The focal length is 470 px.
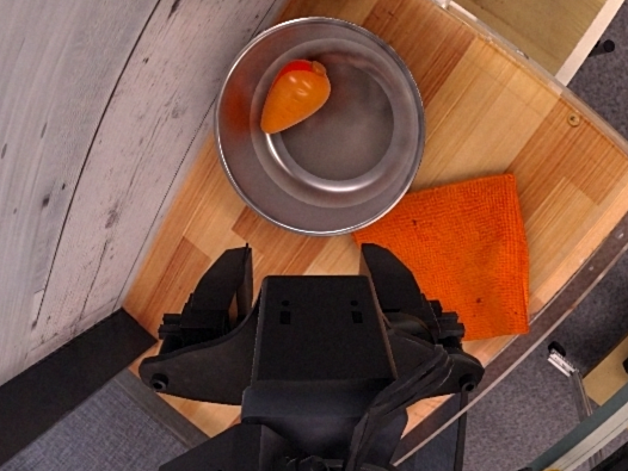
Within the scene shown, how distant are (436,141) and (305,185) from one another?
0.290 ft

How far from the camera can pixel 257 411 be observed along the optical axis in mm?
79

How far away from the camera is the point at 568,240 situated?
26.6cm

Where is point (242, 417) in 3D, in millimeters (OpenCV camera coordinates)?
(-12, 32, 79)

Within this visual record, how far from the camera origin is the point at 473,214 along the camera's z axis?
0.271 meters

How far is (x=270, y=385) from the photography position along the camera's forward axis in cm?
8.4

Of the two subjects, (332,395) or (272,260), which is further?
(272,260)

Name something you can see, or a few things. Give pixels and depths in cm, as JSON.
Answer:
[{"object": "orange carrot", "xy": [293, 85], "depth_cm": 25.5}]

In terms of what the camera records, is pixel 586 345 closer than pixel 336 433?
No

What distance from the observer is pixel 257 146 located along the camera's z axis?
29.8cm

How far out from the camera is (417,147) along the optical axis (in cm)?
23.4

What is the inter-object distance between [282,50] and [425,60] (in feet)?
0.280

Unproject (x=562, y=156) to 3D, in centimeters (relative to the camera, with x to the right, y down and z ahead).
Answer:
(14.9, -4.6, 25.4)

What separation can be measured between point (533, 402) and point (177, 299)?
88.4 cm

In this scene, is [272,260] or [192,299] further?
[272,260]

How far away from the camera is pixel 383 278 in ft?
0.523

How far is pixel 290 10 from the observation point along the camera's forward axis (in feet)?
0.908

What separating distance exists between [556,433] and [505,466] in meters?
0.156
